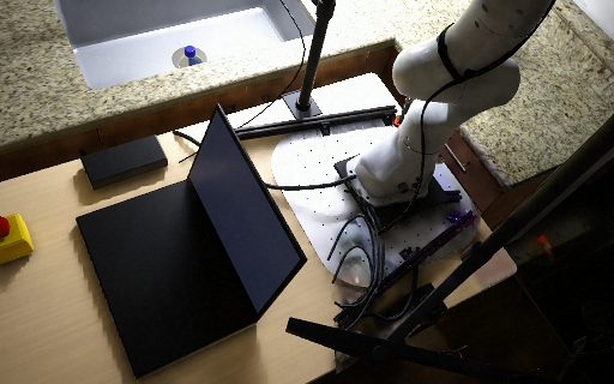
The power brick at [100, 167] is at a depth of 119.9 cm.
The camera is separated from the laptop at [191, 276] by 111.3 cm.
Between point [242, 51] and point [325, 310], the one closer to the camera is point [325, 310].
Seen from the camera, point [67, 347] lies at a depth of 102.2 cm.
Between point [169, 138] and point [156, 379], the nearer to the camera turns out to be point [156, 379].
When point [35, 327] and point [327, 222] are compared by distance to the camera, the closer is point [35, 327].
